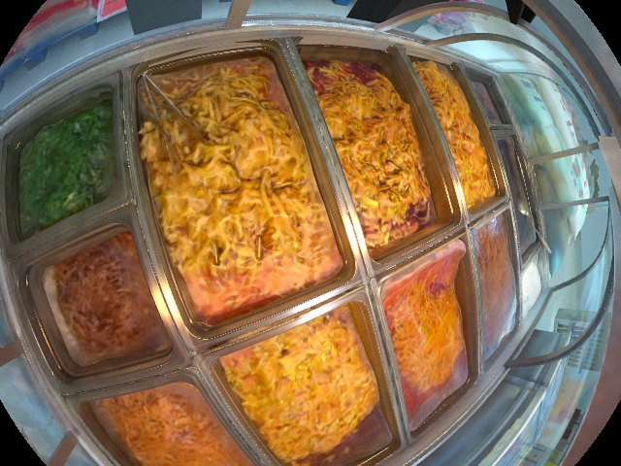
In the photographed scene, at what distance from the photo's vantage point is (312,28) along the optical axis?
377 mm

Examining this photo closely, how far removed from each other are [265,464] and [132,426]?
279mm

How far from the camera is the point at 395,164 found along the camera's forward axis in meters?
0.533

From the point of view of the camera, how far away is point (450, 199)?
0.533m

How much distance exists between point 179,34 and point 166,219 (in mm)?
324

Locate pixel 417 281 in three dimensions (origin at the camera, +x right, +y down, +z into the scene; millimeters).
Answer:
(253, 113, 527)

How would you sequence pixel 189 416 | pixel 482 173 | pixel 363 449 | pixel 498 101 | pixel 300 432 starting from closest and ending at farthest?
pixel 189 416 < pixel 300 432 < pixel 363 449 < pixel 482 173 < pixel 498 101

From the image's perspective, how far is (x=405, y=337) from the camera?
19.97 inches

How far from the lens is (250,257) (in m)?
0.399

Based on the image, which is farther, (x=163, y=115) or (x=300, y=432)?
(x=300, y=432)

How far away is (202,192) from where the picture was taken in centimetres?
35.0

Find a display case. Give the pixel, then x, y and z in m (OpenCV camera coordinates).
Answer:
[570, 187], at (1.074, -0.187, 0.575)

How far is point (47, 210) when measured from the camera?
24.4cm

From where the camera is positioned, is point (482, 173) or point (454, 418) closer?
point (454, 418)

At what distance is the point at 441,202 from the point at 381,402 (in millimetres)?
519

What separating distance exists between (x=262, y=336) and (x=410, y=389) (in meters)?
0.453

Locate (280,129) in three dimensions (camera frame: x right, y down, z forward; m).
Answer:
(-0.053, -0.184, 0.404)

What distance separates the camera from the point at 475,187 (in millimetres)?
621
